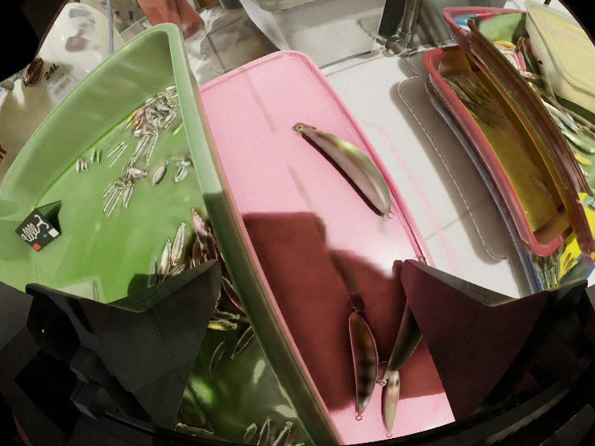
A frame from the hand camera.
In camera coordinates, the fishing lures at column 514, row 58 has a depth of 0.20 m.
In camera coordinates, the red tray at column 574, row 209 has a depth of 0.16 m.
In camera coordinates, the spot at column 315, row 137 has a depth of 0.13 m.
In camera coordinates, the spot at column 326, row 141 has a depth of 0.12 m.
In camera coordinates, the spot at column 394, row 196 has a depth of 0.12 m.
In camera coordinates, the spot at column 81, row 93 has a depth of 0.12 m.
